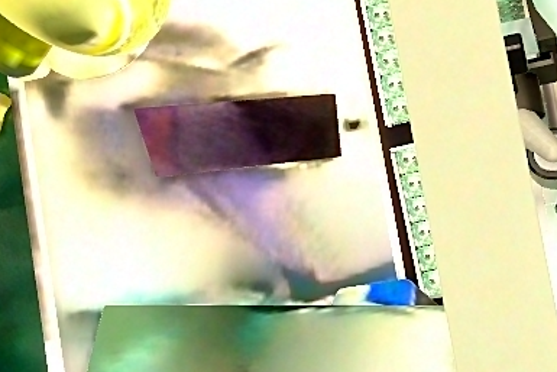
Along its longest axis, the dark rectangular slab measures 20 cm.
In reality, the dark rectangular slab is 7 cm wide.
